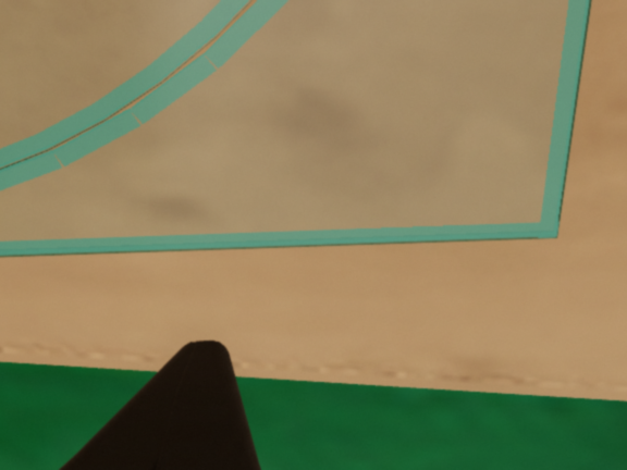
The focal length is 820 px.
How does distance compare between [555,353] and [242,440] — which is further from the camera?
[555,353]

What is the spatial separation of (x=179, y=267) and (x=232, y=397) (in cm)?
4.3

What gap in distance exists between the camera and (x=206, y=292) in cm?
11.7

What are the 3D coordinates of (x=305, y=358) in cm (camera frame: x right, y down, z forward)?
(-0.1, 1.9, 12.4)

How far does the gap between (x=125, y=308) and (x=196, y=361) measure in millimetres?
38

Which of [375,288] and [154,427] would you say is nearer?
[154,427]

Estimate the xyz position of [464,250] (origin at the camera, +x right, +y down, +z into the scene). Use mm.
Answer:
(21, 2, 113)

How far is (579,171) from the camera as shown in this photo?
106 mm

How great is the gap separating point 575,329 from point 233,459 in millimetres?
74

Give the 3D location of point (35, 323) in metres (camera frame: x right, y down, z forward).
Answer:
(-0.041, 0.013, 0.120)

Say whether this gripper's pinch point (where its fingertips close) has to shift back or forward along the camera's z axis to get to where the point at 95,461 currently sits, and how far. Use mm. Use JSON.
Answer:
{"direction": "back", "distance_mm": 35}

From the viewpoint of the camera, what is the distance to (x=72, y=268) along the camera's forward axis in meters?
0.115

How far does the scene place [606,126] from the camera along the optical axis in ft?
0.338

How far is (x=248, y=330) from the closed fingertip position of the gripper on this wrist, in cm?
2.5

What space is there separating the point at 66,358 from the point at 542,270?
7.2 cm

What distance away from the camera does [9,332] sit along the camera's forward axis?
121 millimetres

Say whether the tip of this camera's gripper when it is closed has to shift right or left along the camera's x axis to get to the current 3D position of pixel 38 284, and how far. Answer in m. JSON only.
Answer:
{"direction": "left", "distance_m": 0.027}

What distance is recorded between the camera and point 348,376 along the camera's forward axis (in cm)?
12.6

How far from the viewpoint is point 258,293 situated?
0.117m

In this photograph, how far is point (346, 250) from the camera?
0.113m

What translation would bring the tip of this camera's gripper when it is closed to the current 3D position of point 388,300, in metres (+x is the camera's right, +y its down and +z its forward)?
(0.023, -0.008, 0.022)

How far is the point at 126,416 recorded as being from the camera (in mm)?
70

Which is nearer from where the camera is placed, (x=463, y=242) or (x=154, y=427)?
(x=154, y=427)

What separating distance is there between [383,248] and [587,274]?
0.029 metres
